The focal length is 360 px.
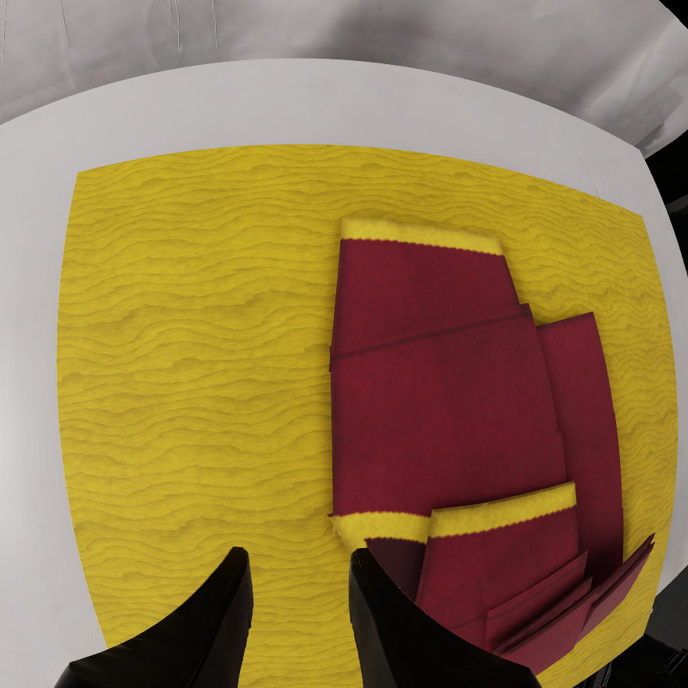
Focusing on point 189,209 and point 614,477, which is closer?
point 189,209

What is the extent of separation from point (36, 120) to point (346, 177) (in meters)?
0.37

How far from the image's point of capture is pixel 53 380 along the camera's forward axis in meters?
0.21

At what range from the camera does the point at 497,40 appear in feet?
1.19

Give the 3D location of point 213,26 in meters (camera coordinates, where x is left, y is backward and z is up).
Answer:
(0.145, -0.305, 0.407)

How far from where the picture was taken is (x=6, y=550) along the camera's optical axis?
0.553 ft

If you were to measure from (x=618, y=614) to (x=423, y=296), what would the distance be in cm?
34.2

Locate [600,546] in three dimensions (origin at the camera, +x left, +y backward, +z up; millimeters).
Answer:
(-192, -184, -137)

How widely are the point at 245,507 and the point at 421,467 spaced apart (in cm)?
8.6

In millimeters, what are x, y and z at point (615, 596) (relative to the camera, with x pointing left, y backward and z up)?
(-201, -157, -168)

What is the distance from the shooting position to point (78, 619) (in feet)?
0.57

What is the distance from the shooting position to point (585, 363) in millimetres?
199

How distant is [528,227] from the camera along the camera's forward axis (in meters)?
0.22

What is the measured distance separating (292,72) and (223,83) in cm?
7.1

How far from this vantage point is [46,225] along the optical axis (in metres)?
0.23

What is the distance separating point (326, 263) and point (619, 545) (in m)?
0.29

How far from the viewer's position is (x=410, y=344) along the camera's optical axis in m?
0.17

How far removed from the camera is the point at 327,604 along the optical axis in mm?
151

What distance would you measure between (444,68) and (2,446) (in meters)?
0.72

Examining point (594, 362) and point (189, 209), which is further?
point (594, 362)
